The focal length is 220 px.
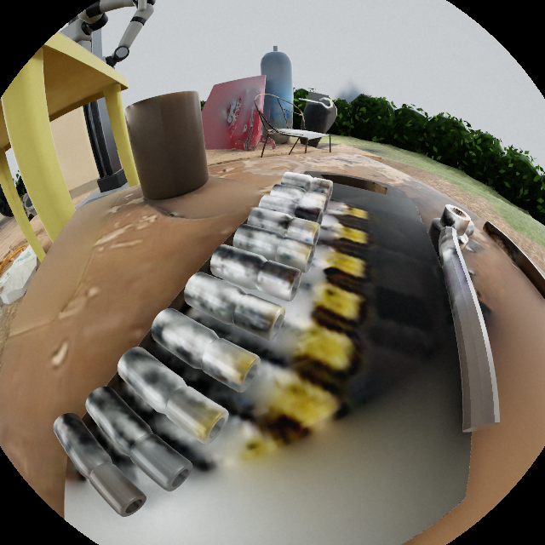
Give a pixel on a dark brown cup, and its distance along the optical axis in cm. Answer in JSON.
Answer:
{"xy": [163, 149], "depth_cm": 15.5}

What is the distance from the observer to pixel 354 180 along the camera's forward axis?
19.2 centimetres

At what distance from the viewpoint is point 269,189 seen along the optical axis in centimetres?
19.6

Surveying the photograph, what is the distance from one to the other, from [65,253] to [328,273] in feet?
0.69

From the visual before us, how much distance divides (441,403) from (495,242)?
20.4 cm

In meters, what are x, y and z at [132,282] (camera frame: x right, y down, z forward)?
(-0.079, 0.006, 0.109)

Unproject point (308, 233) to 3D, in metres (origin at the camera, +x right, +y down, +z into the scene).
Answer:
(0.016, -0.017, 0.095)

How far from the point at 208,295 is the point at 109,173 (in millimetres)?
1299

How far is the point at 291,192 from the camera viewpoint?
0.12 metres

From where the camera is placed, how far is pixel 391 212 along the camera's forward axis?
13.8 centimetres

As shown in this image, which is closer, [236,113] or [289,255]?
[289,255]

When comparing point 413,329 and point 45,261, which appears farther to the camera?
point 45,261

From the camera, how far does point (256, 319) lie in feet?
0.21

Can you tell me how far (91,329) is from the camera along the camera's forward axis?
0.08m

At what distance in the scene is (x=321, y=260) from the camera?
0.10m

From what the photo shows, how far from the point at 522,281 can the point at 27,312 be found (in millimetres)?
383

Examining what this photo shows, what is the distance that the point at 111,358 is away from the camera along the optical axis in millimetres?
74

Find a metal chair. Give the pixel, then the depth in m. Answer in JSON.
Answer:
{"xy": [313, 135], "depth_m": 1.243}

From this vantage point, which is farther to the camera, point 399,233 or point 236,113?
point 236,113

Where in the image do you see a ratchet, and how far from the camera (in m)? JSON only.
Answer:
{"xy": [456, 232], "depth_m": 0.102}

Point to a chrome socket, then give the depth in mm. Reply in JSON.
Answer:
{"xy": [166, 467], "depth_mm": 32}
